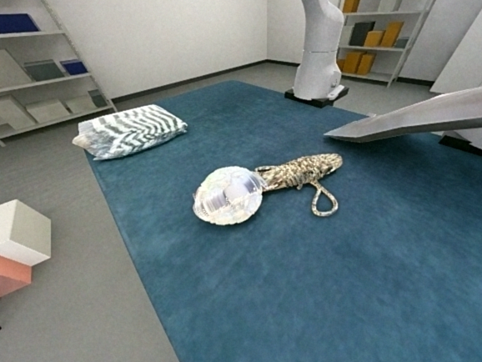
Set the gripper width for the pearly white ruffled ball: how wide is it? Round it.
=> 9 cm
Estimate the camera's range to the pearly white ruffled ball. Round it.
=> 22 cm
